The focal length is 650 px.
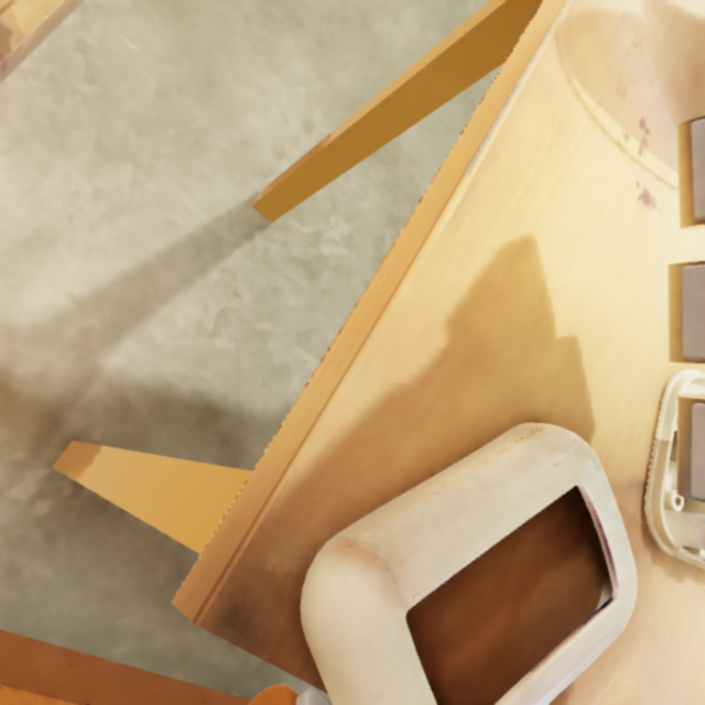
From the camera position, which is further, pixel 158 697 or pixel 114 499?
pixel 158 697

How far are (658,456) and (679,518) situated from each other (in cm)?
2.3

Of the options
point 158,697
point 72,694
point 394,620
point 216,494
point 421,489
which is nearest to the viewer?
point 394,620

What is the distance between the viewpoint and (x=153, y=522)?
33.1cm

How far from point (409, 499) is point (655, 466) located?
0.102 meters

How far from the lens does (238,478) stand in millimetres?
277

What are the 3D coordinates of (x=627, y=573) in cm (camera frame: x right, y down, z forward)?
(7.7, 6.2, 18.1)

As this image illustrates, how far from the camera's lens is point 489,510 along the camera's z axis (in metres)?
0.161

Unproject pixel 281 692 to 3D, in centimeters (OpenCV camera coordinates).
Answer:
(-1.3, 6.4, 12.3)

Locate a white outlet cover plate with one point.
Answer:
(442, 523)

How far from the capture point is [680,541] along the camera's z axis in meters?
0.218

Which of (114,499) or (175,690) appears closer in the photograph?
(114,499)

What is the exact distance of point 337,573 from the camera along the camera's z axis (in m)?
0.146

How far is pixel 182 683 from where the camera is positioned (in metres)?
0.668

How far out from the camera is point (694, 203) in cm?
17.5

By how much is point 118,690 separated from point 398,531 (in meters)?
0.527

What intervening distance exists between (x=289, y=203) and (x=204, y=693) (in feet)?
1.960

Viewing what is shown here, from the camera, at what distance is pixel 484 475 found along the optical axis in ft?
0.549
